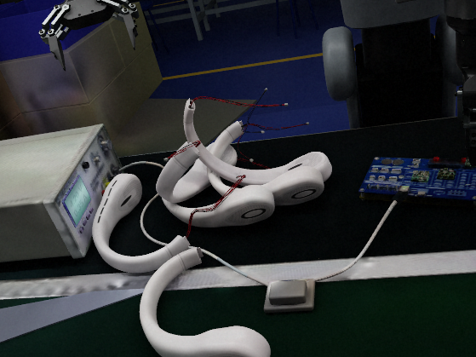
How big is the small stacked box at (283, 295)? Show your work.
True size ≈ 5.9 cm
Endpoints: (265, 296), (314, 294)
Size in the image = sqrt((314 - 265)^2 + (296 - 294)^2) = 49 px
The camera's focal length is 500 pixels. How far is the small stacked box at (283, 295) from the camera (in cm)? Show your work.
Depth = focal length * true size / size in the image = 500 * 5.9 / 49 = 60.2 cm
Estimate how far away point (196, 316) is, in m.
0.625
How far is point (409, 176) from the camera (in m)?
0.756
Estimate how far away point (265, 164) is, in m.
0.912
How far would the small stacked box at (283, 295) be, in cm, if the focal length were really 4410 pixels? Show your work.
Depth = focal length * true size / size in the image = 4410 * 5.9 / 49 = 531.0 cm
